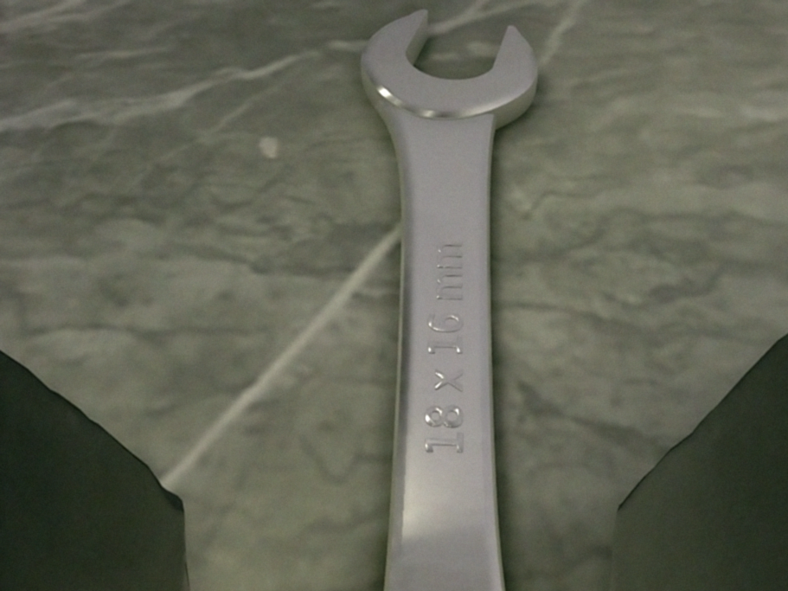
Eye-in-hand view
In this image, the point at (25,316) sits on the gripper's left.
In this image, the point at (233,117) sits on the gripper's left.
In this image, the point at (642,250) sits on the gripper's right.
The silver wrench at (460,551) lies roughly 4 cm from the fingertips.
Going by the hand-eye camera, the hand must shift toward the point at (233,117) up.
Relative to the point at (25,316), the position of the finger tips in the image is lower.
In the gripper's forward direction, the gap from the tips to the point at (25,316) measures 6 cm.
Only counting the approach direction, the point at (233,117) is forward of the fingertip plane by 11 cm.
